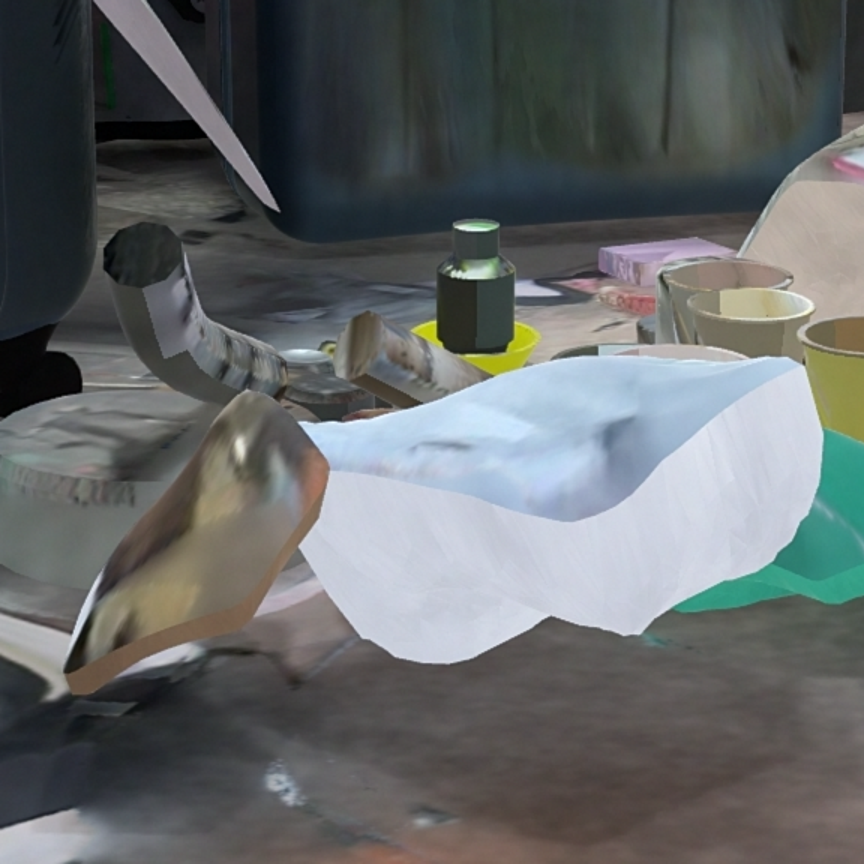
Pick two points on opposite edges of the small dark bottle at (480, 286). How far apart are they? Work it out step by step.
Physical size ≈ 5.2 cm
Opposite edges: (436, 286), (514, 286)
Size in the image = 514 - 436 = 78 px
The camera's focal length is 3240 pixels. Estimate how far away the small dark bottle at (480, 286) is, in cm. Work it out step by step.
Distance from the camera = focal length · physical size / size in the image = 3240 · 5.2 / 78 = 216.0 cm
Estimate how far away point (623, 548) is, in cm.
146.3
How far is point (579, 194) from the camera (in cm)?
252.4
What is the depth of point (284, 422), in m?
1.569
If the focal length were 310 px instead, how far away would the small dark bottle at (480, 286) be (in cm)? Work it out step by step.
Distance from the camera = focal length · physical size / size in the image = 310 · 5.2 / 78 = 20.7 cm
